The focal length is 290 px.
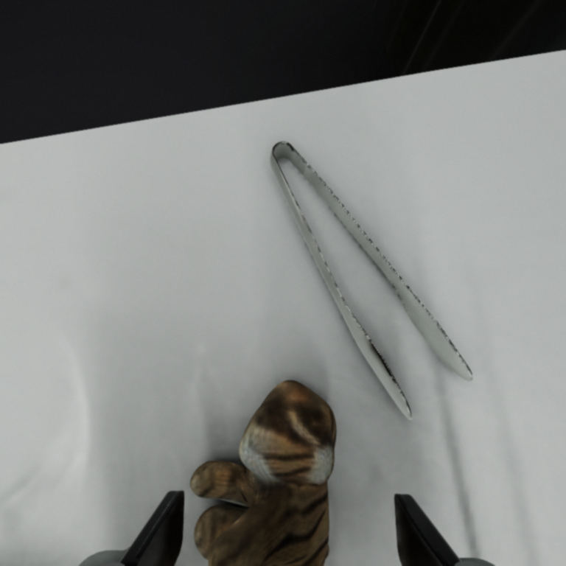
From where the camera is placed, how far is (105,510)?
21.9cm

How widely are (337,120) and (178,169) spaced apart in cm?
14.6

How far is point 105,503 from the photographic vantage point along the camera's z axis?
219mm

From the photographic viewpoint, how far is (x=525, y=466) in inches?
8.75

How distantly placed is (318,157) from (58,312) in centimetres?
25.2

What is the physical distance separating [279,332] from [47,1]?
168.0cm

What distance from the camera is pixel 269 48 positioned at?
1.08 metres

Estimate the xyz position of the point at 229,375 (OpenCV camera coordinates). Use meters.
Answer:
(-0.043, 0.074, 0.230)

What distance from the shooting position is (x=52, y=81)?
106.8 centimetres

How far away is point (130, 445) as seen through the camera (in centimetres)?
22.4

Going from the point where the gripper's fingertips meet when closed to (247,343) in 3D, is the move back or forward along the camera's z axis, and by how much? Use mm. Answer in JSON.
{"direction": "forward", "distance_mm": 107}

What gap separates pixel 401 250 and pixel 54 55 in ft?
4.97

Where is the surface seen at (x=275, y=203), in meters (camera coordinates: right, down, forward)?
(-0.006, -0.068, 0.245)

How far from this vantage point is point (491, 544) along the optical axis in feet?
0.71

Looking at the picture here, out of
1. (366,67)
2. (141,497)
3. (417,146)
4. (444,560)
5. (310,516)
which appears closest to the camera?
(444,560)

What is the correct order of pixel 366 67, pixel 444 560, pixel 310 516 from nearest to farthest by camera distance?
pixel 444 560 < pixel 310 516 < pixel 366 67

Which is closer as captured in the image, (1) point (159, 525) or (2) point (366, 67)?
(1) point (159, 525)

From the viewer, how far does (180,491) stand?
111 mm

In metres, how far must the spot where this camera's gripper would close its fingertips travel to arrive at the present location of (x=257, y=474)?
0.06

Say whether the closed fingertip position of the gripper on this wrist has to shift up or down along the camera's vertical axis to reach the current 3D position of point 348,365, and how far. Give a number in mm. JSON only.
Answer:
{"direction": "up", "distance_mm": 27}

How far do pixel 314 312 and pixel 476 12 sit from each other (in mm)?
851

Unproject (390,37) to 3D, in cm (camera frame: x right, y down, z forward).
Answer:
(38.7, -87.8, 103.3)

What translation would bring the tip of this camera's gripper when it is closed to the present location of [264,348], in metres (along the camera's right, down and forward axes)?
(-0.017, -0.041, 0.107)

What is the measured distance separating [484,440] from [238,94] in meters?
1.21

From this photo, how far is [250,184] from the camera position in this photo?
0.811ft

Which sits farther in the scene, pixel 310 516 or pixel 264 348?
pixel 264 348
